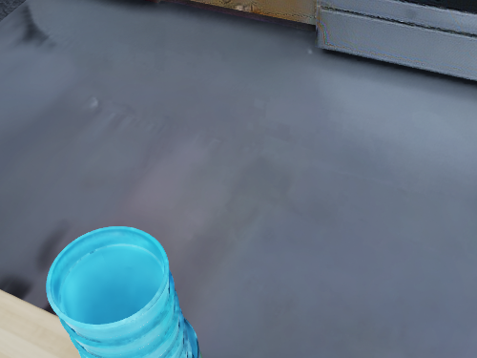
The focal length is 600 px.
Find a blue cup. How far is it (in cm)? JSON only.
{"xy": [113, 305], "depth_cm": 43.6}
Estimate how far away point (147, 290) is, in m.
0.43
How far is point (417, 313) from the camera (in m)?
1.78
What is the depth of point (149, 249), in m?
0.39
